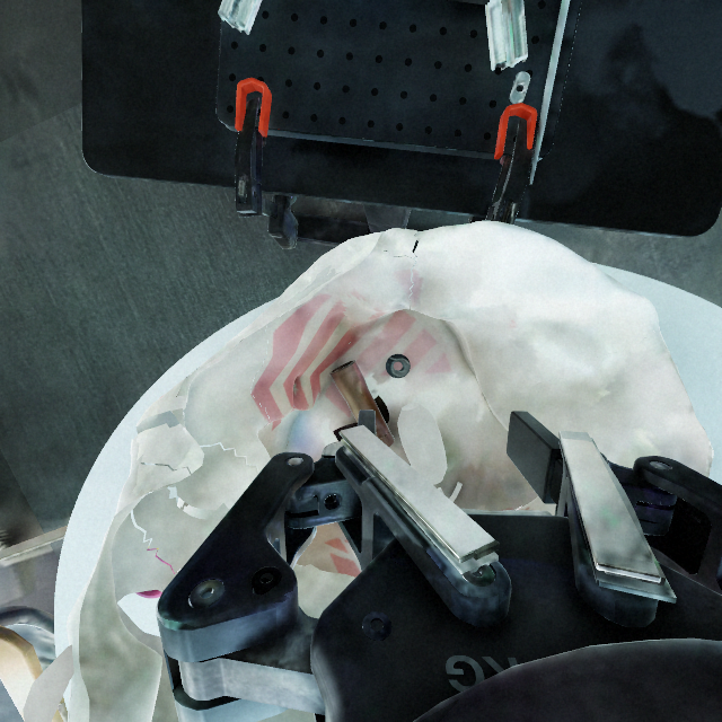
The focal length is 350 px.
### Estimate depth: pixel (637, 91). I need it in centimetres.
30.7 centimeters.

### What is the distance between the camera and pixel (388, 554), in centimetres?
7.7 centimeters.

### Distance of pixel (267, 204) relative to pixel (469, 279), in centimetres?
24.4 centimeters.

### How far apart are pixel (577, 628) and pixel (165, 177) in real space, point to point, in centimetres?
43.1 centimeters.

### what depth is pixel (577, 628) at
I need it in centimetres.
6.1 centimeters.

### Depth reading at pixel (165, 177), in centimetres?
34.8 centimeters.

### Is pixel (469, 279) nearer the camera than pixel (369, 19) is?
Yes.

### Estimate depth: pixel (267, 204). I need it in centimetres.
35.9 centimeters.

